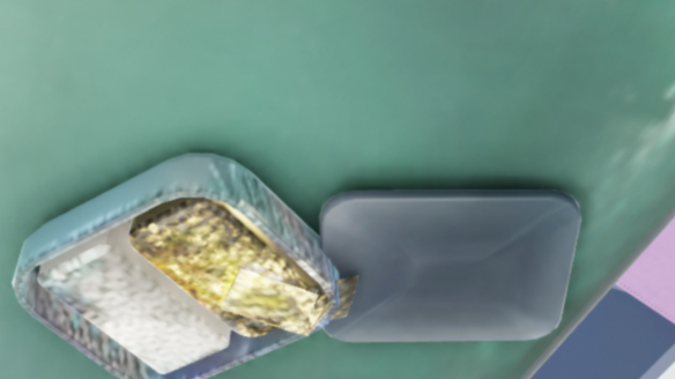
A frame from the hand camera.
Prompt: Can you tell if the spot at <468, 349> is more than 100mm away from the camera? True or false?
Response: True

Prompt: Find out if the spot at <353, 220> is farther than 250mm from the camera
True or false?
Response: False

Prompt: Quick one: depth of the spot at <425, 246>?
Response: 200mm

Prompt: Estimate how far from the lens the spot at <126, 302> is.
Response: 204mm

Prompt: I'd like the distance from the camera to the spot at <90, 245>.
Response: 198mm

